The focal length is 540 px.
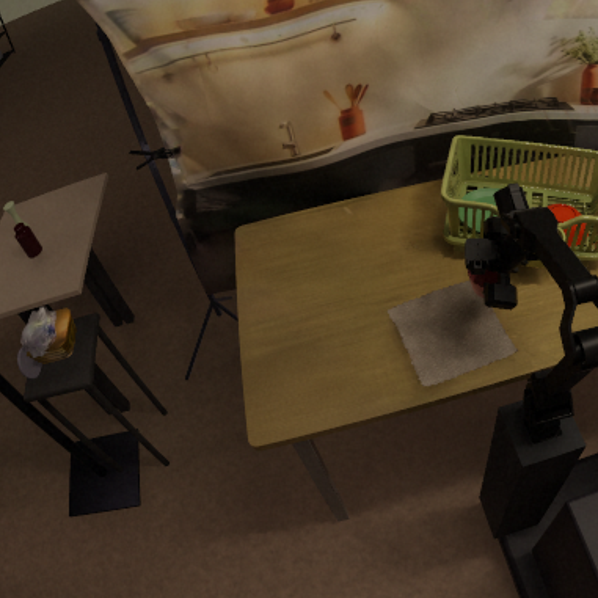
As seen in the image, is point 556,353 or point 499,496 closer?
point 556,353

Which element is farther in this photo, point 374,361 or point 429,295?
point 429,295

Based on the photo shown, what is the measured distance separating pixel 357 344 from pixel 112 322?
1.566 m

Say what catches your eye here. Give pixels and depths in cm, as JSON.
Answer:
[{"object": "grey cloth", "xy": [454, 331], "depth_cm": 116.3}]

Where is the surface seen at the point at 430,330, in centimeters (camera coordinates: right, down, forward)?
(29.3, 7.0, 117.8)

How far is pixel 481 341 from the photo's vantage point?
1129mm

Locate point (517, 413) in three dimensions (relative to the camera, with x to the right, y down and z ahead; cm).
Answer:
(43.4, 23.4, 100.9)

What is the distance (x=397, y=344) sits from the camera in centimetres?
117.6

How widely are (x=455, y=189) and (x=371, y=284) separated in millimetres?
351

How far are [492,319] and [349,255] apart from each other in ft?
1.335

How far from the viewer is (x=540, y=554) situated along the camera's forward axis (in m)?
1.235

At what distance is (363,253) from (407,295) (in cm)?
18.3

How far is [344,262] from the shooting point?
4.474 ft

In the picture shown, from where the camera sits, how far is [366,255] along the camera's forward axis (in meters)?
1.366

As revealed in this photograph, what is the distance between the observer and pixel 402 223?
1.415 metres

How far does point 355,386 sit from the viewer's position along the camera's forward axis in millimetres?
1131

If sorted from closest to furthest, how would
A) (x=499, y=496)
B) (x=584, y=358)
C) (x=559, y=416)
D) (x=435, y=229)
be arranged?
(x=584, y=358), (x=559, y=416), (x=499, y=496), (x=435, y=229)

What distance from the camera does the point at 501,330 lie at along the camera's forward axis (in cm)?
113.7
